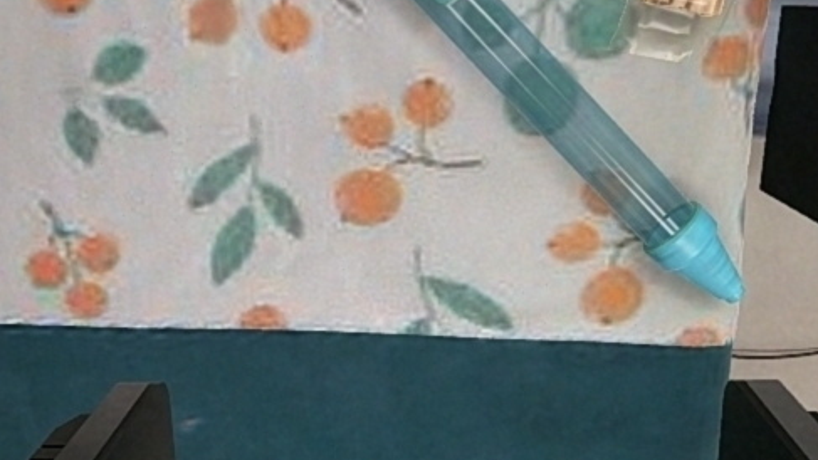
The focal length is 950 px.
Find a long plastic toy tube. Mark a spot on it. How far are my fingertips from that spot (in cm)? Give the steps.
Where the fingertips would meet: pixel (443, 421), depth ~ 15.4 cm
Long plastic toy tube: pixel (519, 73), depth ~ 38.5 cm
Ahead = object depth - fingertip depth = 38.5 - 15.4 = 23.1 cm
Right of the fingertips ~ 4.1 cm
Down from the fingertips ~ -10.5 cm
Straight-line distance = sqrt(ahead**2 + right**2 + down**2) = sqrt(23.1**2 + 4.1**2 + (-10.5)**2) = 25.7 cm
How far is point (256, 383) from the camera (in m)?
0.458
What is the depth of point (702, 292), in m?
0.439
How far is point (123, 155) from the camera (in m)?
0.427
